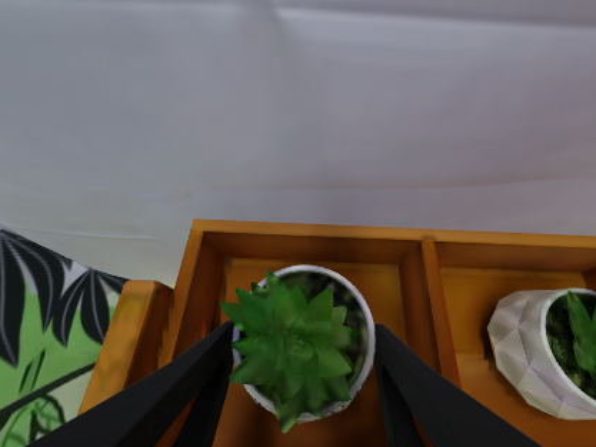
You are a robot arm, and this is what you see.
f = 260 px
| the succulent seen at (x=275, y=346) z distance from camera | 0.085 m |
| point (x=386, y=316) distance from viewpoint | 0.161 m |
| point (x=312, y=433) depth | 0.135 m |
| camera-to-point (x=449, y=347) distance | 0.115 m |
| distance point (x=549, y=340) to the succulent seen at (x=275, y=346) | 0.134 m |
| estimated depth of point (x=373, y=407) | 0.139 m |
